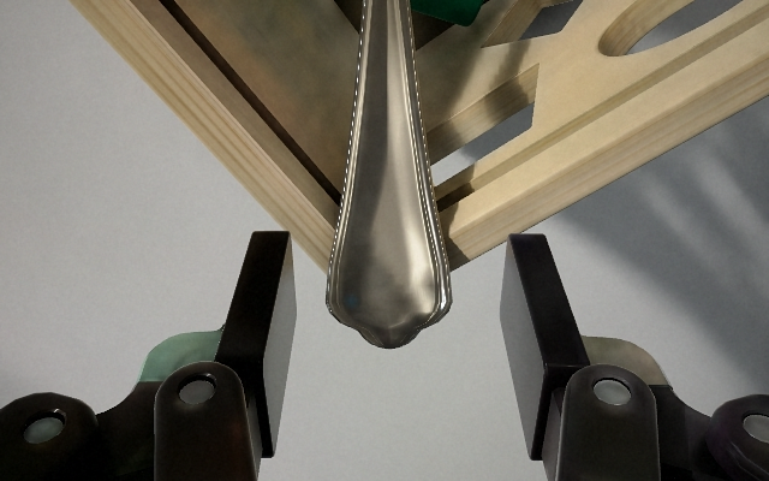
Prompt: Compute the distance from the fingertips to the surface at column 177, row 247.
Response: Roughly 0.208 metres.

Prompt: Measure the sideways offset of the surface at column 639, row 255 from the jaws.
Response: 0.115 metres right.

Prompt: how far left or right do the fingers have to go to be in line with the surface at column 18, row 319
Response: 0.187 metres left.

Prompt: if the hand moves 0.064 metres straight ahead, does it still fall short of the surface at column 639, row 255
(Y/N)
Response: Y.

Prompt: How far forward is the surface at column 18, row 319, measured from the fingertips along where the gripper points?
Response: Roughly 0.156 metres.

